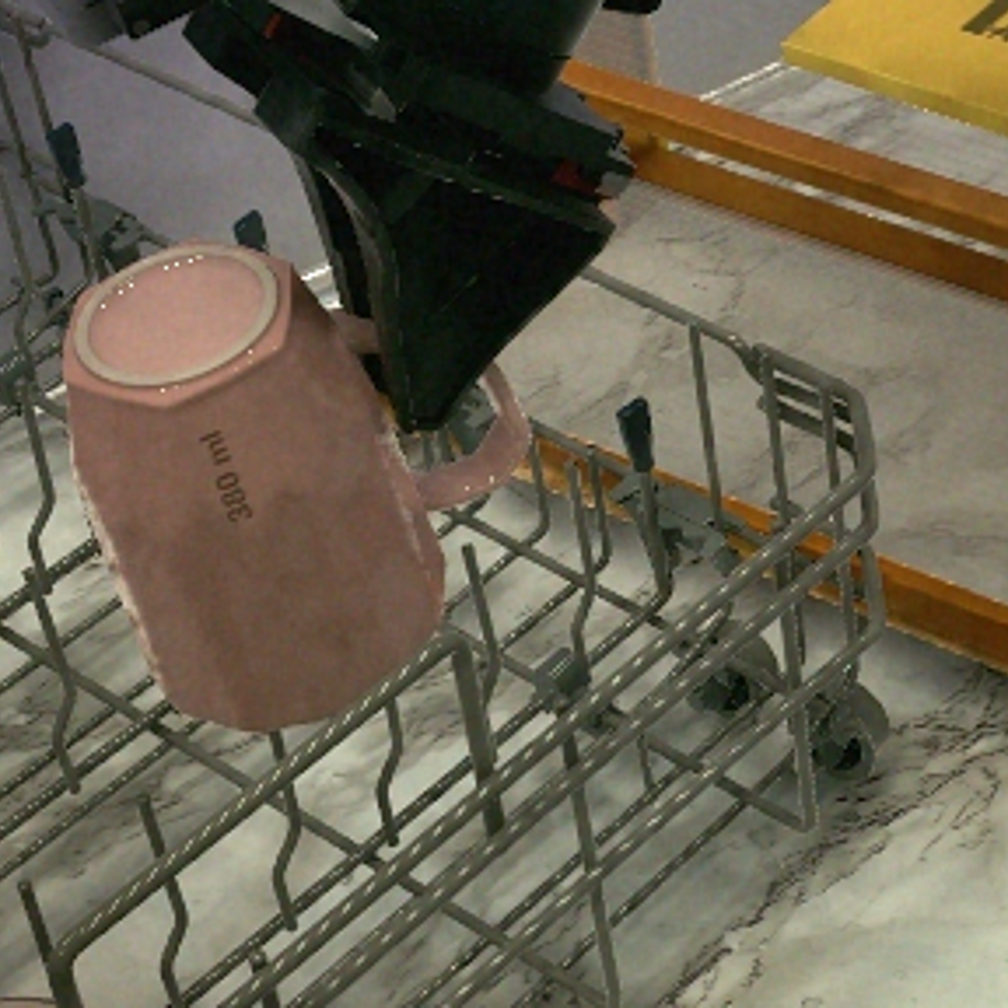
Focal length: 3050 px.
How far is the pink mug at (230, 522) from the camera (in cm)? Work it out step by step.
Physical span ~ 11.4 cm
Opposite edges: (154, 682), (334, 308)
Span in the image = sqrt((334 - 154)**2 + (682 - 308)**2) = 415 px
Depth = focal length * physical span / span in the image = 3050 * 11.4 / 415 = 83.8 cm
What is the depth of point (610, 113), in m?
1.030
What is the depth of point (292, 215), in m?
1.265
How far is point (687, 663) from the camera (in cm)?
99.5
